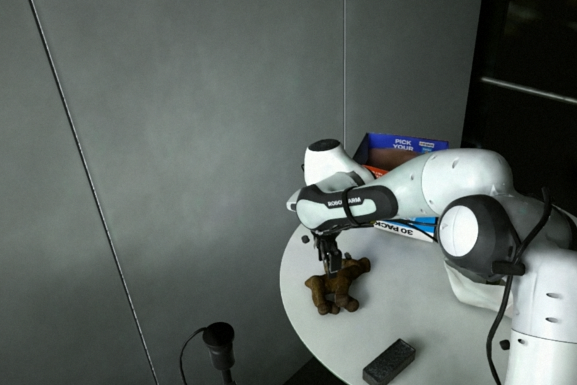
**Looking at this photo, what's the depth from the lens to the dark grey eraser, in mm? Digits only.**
1120

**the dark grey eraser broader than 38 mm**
Yes

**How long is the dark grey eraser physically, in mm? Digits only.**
130

